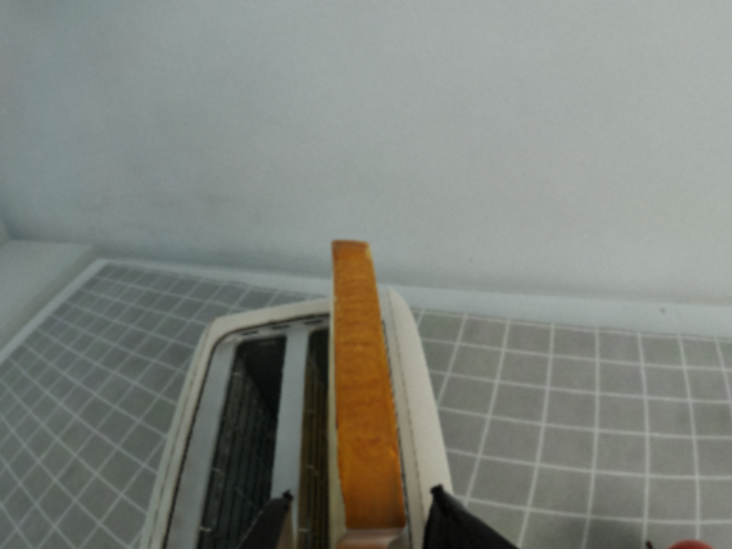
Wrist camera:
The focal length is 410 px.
point (x=271, y=233) depth from viewpoint	20.4 inches.
measured depth of point (x=358, y=364)	4.8 inches.
point (x=268, y=126) distance to camera	16.4 inches.
proximity winner point (x=139, y=393) vs point (x=497, y=8)	Point (x=497, y=8).
foreground pick, point (x=90, y=38) vs point (x=702, y=384)	Point (x=702, y=384).
point (x=497, y=8)–point (x=358, y=364) distance	12.2 inches.
